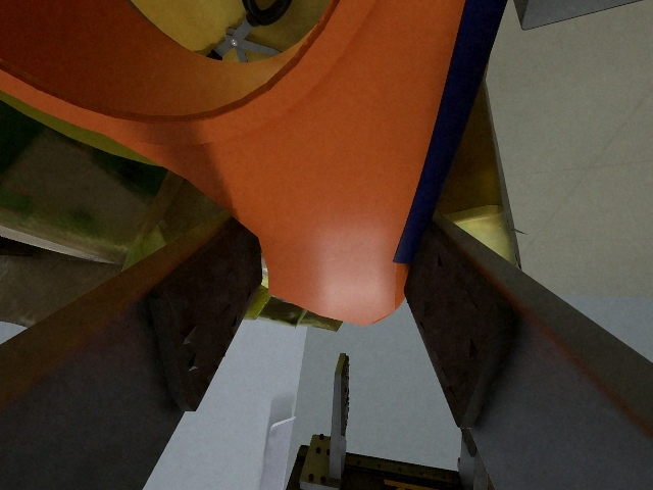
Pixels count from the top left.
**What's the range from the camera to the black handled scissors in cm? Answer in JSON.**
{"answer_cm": 18.9}

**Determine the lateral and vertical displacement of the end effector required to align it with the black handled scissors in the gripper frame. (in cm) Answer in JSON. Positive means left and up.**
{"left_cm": 5.1, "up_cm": 10.5}

